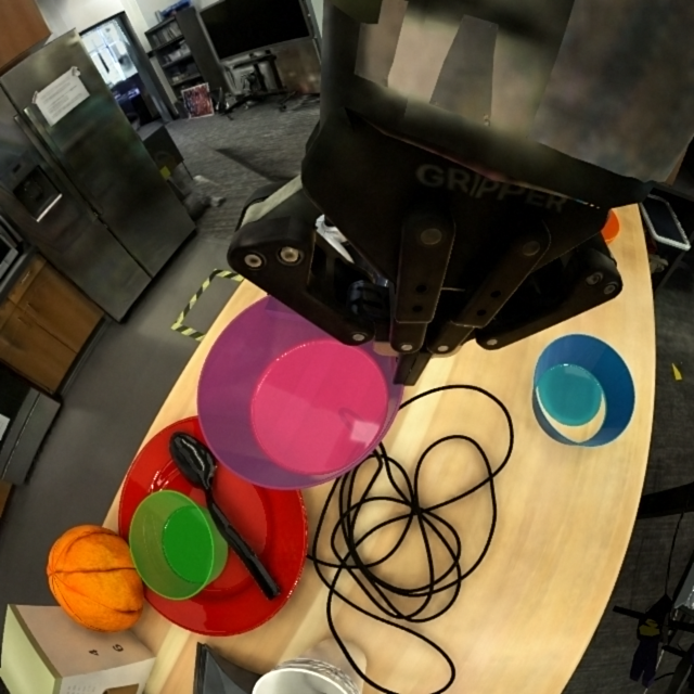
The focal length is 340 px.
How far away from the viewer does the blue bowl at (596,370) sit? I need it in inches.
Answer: I'd say 12.2 inches.
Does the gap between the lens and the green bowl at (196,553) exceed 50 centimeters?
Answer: No.
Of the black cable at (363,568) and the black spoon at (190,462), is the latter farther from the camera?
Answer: Yes.
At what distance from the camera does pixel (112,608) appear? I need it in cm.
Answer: Depth: 22.3 centimeters.
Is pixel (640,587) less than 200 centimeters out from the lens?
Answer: Yes.
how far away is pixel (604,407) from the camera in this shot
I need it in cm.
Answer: It's about 29.8 centimeters away.
